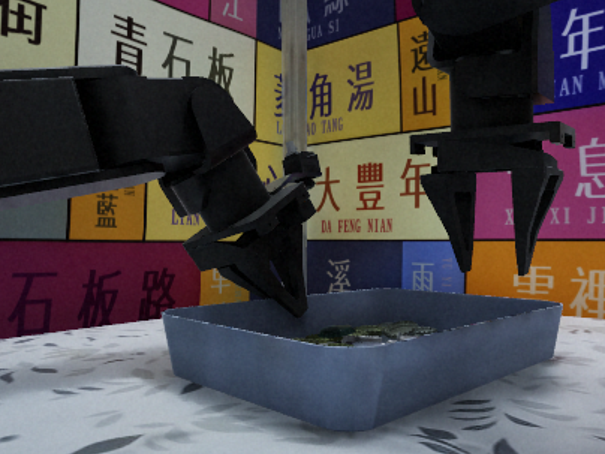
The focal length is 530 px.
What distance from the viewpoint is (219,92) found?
0.40 m

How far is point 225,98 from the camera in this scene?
0.40m

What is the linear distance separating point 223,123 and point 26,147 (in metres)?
0.13

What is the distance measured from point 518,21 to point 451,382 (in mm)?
226

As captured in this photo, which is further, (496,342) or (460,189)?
(460,189)

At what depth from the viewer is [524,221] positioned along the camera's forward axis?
34.6 cm

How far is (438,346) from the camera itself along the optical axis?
28.3cm

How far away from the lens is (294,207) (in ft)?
1.37

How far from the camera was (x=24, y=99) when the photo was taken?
31.8 cm

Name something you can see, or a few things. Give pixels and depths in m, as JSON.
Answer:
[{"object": "blue tray", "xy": [478, 346], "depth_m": 0.316}]

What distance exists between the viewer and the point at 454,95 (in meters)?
0.37

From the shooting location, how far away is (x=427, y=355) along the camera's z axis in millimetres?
277

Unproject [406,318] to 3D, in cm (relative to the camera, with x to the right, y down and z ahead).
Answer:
(10.3, 9.0, 52.2)

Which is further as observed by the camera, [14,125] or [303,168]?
[303,168]

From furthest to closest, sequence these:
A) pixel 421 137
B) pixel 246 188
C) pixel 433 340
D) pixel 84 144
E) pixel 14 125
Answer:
pixel 246 188, pixel 421 137, pixel 84 144, pixel 14 125, pixel 433 340

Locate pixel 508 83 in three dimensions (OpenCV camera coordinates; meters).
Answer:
(0.134, -0.093, 0.340)

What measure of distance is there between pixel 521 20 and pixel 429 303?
27.0 centimetres

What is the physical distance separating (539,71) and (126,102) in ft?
0.89
